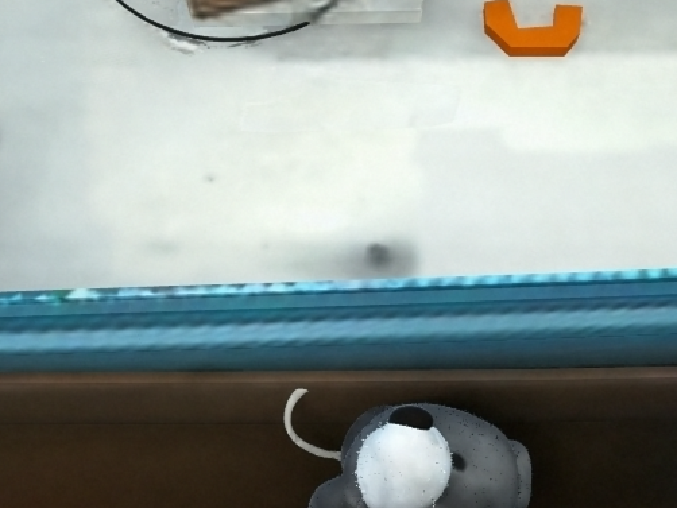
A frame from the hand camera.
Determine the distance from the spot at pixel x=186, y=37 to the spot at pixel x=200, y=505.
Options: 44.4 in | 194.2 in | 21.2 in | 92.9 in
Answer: 44.4 in
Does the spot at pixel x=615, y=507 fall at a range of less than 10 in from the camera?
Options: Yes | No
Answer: Yes
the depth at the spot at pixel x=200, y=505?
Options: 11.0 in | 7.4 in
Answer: 7.4 in
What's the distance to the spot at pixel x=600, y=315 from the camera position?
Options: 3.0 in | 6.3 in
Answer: 6.3 in
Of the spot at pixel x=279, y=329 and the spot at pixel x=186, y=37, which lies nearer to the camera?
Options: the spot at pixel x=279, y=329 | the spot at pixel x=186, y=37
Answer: the spot at pixel x=279, y=329
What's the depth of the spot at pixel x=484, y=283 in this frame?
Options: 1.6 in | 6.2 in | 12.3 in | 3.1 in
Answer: 6.2 in
